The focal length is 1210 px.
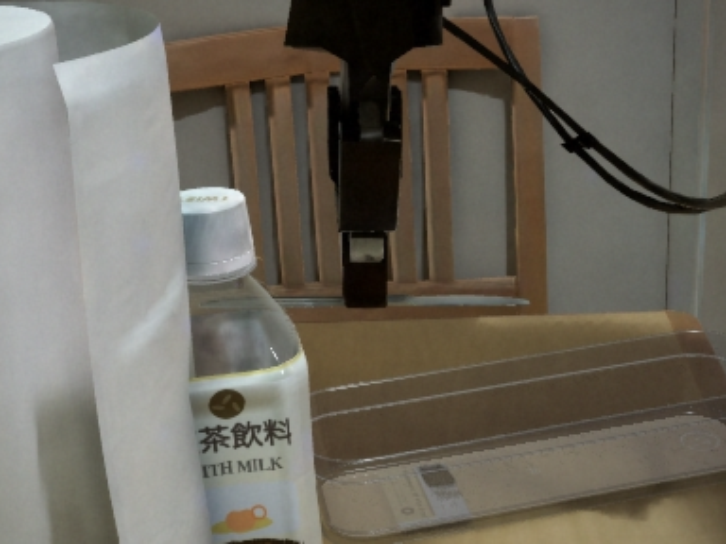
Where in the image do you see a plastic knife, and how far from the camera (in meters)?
[507,301], 0.608 meters

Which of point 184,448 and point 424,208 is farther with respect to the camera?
point 424,208

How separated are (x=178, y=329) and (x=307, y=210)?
113.7 cm

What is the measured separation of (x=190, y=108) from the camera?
4.866 ft

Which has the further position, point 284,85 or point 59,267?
point 284,85

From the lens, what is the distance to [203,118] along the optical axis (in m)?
1.486

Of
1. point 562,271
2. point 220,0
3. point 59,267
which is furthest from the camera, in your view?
point 562,271

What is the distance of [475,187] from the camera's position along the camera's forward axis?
1496 mm

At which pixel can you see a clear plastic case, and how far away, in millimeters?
[626, 442], 604 millimeters

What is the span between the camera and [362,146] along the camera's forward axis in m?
0.526

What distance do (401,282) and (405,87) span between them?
239mm

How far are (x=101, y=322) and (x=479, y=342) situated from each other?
0.496 meters

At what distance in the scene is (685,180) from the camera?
1.466m

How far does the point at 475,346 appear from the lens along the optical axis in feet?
2.658

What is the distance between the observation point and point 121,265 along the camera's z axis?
1.140 ft

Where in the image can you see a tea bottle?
[269, 458]

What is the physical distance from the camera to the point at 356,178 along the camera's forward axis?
1.769 ft

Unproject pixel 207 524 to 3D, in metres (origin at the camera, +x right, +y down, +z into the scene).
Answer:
(-0.054, 0.087, 0.416)

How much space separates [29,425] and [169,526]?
0.055 metres

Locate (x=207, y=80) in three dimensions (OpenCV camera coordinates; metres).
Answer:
(-0.185, -0.228, 1.438)
